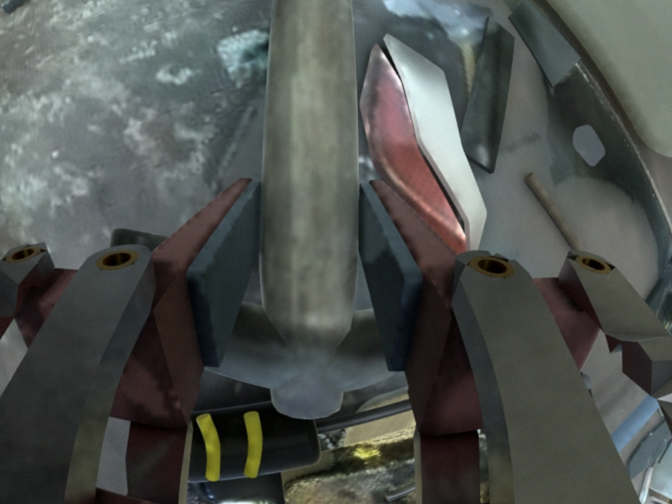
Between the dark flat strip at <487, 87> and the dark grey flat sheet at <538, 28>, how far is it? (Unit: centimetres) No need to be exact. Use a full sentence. Between the dark grey flat sheet at <538, 28> and the dark flat strip at <487, 87>, the distance is 10 cm.
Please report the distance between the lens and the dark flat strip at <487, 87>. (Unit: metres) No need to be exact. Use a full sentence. The distance from the camera to the dark flat strip at <487, 87> is 0.19 m.
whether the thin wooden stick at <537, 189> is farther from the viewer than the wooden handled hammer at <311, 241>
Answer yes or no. Yes.
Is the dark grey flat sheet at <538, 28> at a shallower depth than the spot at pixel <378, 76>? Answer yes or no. No.
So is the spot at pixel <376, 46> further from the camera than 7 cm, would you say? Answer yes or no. Yes.
